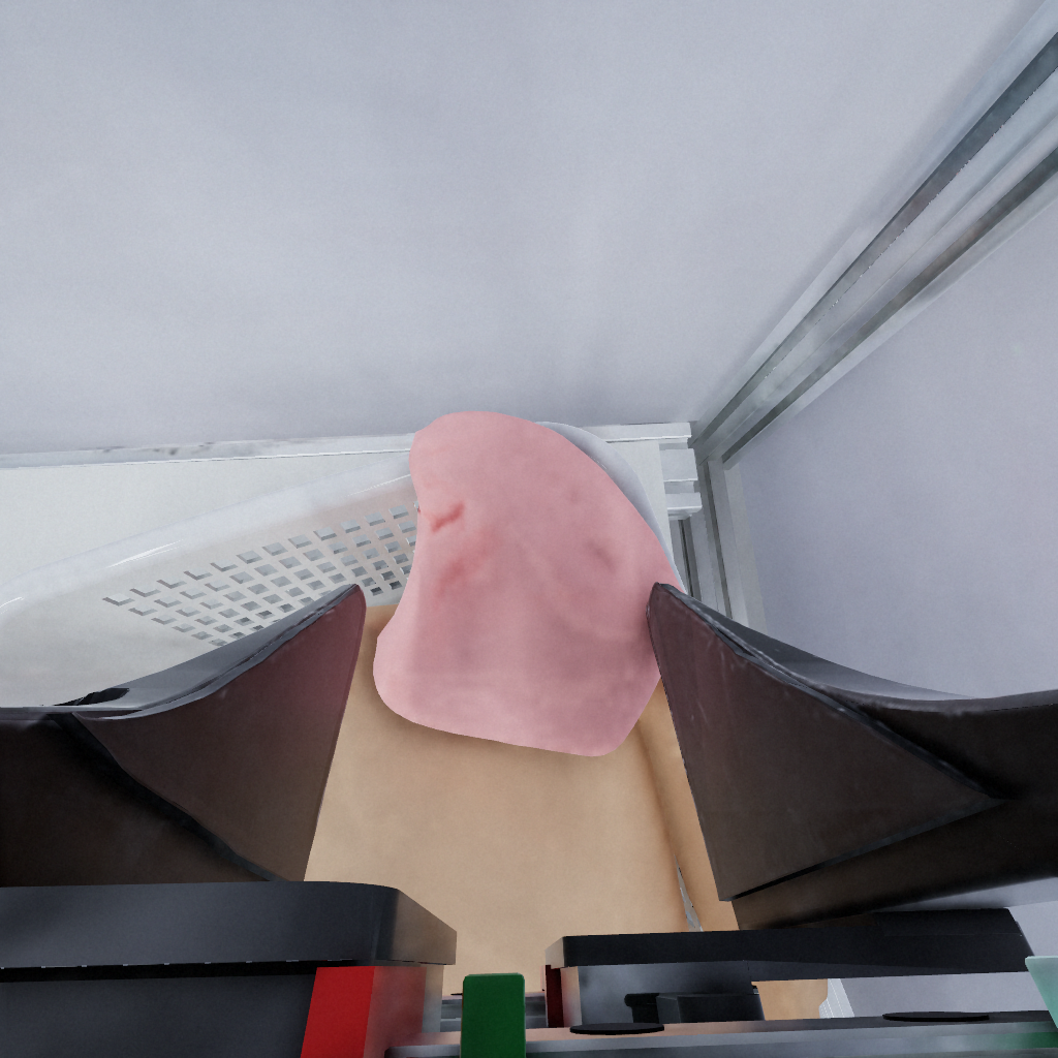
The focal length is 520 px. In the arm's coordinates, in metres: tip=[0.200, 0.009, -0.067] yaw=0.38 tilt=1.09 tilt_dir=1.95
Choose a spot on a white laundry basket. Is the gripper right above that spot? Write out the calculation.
White laundry basket: pixel (49, 619)
Where the gripper would land: (507, 589)
Error right in the image ~ -0.175 m
Error up in the image ~ -0.005 m
Image right, in the arm's axes = (cos(yaw), sin(yaw)) = (cos(0.38), sin(0.38)) = (0.929, 0.371)
Image up, in the arm's axes = (-sin(yaw), cos(yaw)) = (-0.371, 0.929)
Move = error right * image right + error up * image up = -0.175 * (0.929, 0.371) + (-0.005) * (-0.371, 0.929) = (-0.161, -0.070) m
Goal = tip + move = (0.200, 0.009) + (-0.161, -0.070) = (0.039, -0.061) m
Distance to move = sqrt((-0.161)**2 + (-0.070)**2) = 0.176 m
Lined up (within 0.02 m)? 0.176 >= 0.02, so no
